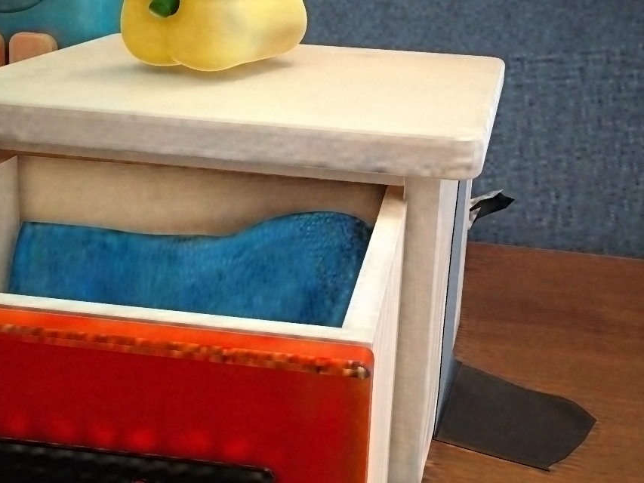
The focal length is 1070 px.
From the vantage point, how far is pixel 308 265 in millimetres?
274

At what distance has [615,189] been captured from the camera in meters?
0.498

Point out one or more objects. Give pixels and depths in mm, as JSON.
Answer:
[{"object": "white drawer box", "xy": [437, 106], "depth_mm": 286}]

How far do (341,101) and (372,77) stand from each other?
4.5 centimetres

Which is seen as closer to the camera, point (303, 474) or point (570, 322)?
point (303, 474)

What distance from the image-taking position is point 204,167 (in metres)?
0.271

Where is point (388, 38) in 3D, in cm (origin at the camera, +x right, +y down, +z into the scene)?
(3.1, -9.4, 49.7)

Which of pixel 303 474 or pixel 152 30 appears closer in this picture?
pixel 303 474

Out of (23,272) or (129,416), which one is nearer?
(129,416)

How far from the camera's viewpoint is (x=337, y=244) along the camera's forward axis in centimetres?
27.5

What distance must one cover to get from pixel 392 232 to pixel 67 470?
0.091 metres

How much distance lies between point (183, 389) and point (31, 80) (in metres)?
0.157

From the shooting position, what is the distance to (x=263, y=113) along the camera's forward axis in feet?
0.876

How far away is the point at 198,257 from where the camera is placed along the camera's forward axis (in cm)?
28.4

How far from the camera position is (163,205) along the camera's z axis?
0.286 m

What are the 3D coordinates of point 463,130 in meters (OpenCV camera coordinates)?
(0.034, -0.026, 0.257)

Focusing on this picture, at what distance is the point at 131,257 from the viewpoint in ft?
0.942

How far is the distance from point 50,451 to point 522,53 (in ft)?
1.181
